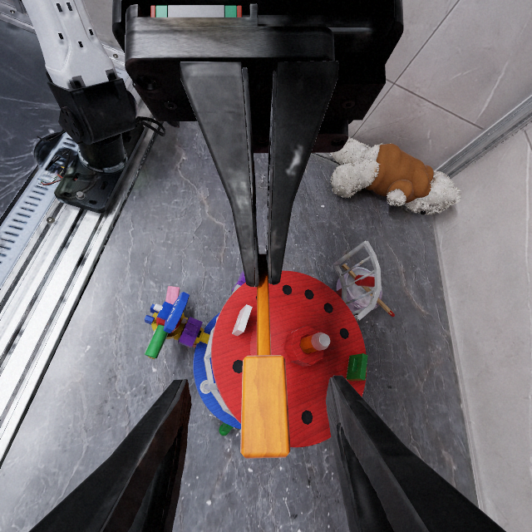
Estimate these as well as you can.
1. find the forward offset of the green cylinder @ x=155, y=349 from the fingertips along the gripper's axis
No need to be exact.
16 cm
2. The wooden cylinder @ x=311, y=344: how far in front of the fingers, along the direction the hand points? No need to be exact.
11 cm
3. The gripper must shift which way to line up with the green cylinder @ x=155, y=349, left or right?
left
